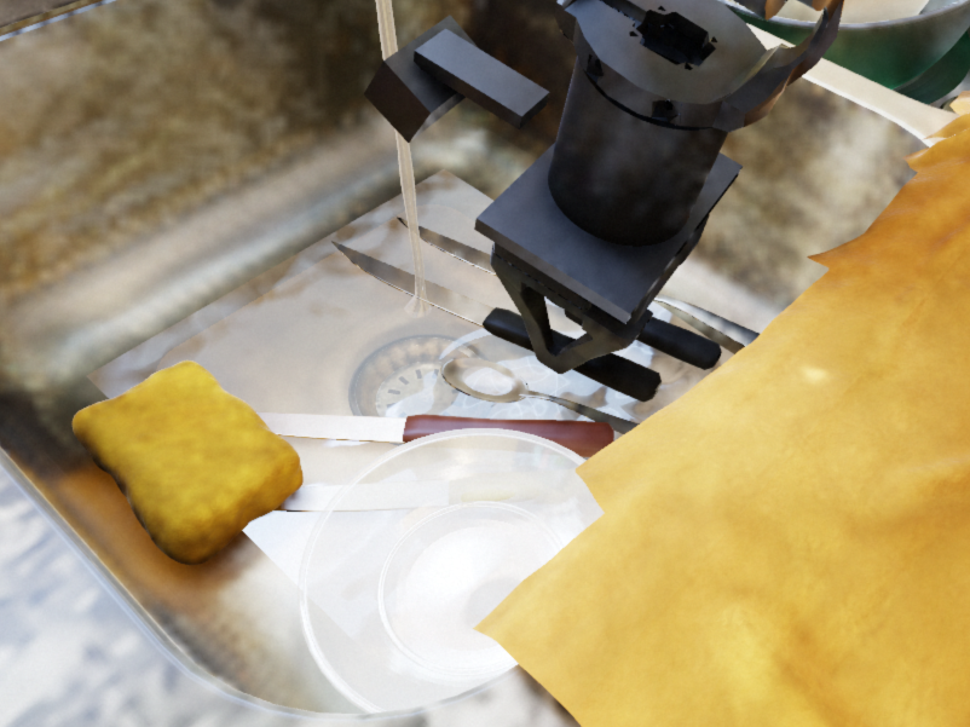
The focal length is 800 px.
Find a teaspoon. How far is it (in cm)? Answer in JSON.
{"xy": [456, 381], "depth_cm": 38.5}
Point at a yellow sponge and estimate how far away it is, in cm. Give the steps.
Pixel: (179, 461)
Opposite edges: (126, 498), (251, 406)
Span in pixels = √((251 − 126)² + (498 − 406)²) = 155 px
True span ≈ 5.9 cm
Distance = focal length × true span / span in pixels = 800 × 5.9 / 155 = 30.5 cm
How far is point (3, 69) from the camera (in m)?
0.329
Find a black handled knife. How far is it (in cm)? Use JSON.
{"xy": [443, 296], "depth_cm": 41.7}
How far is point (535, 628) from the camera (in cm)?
15.8
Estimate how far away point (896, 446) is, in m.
0.189
